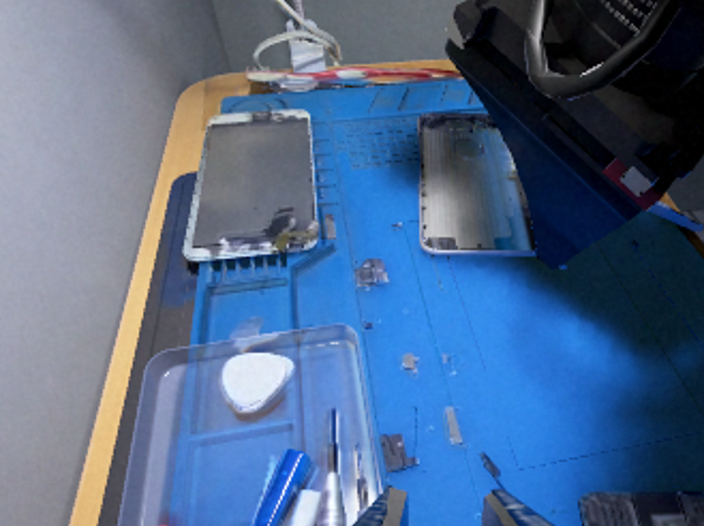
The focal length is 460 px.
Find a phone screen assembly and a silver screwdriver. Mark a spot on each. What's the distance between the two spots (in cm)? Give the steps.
Phone screen assembly: pixel (272, 167), depth ≈ 30.7 cm
Silver screwdriver: pixel (326, 520), depth ≈ 16.6 cm
Difference in the image plane ≈ 18.3 cm
Depth difference = 30.7 - 16.6 = 14.1 cm
Straight-line distance = √(difference in the image plane² + depth difference²) = √(18.3² + 14.1²) = 23.1 cm
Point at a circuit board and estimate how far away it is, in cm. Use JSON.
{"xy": [600, 520], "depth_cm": 18.7}
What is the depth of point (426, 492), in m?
0.195
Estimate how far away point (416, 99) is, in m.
0.397
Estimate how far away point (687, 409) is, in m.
0.222
